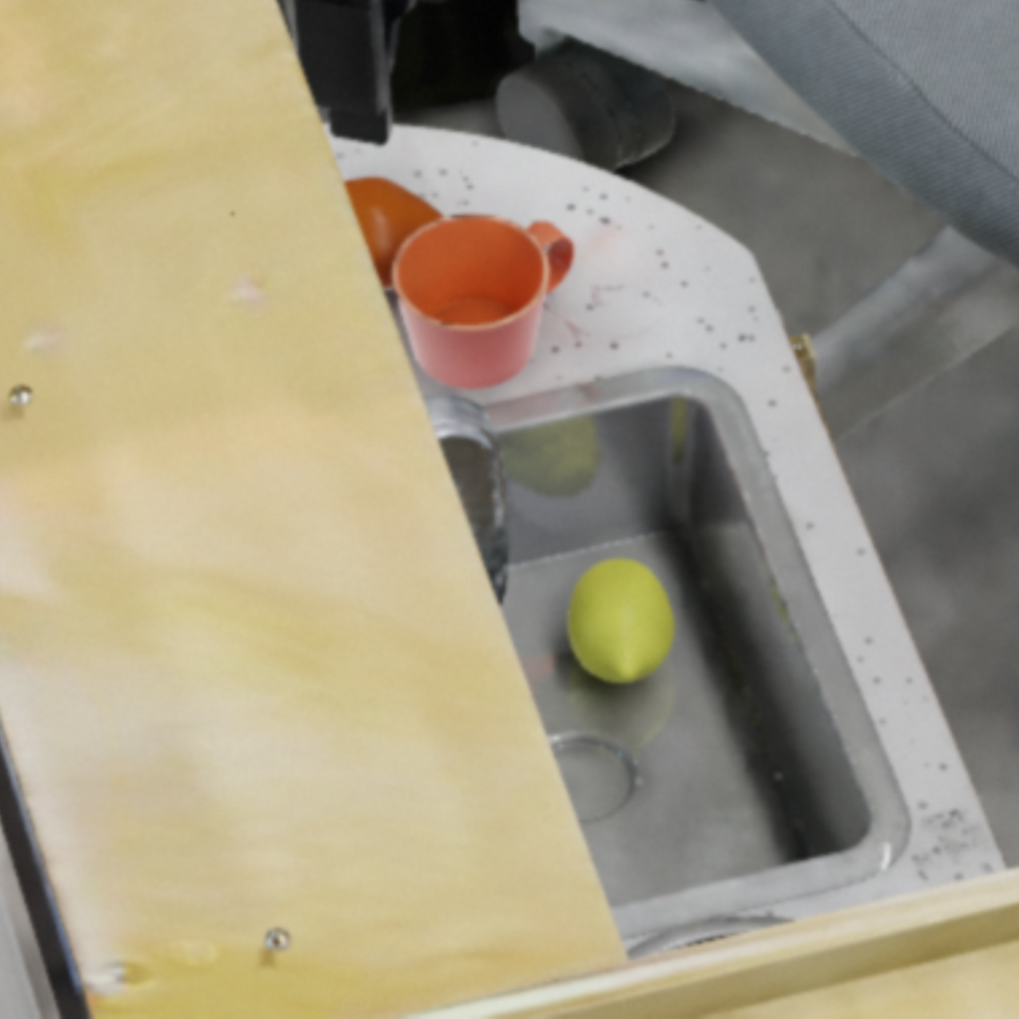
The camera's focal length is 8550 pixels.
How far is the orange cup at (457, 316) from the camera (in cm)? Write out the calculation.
Real size ≈ 6.4 cm
Opposite edges: (432, 375), (502, 217)
Size in the image = √((502 - 432)² + (375 - 217)²) = 173 px
Depth = focal length · real size / size in the image = 8550 · 6.4 / 173 = 316.3 cm
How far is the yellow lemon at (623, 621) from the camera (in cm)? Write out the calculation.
Real size ≈ 3.9 cm
Opposite edges: (567, 621), (674, 621)
Size in the image = 674 - 567 = 107 px
Depth = focal length · real size / size in the image = 8550 · 3.9 / 107 = 311.6 cm
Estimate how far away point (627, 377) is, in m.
3.160
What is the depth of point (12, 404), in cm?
258.4
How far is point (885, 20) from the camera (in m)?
3.411
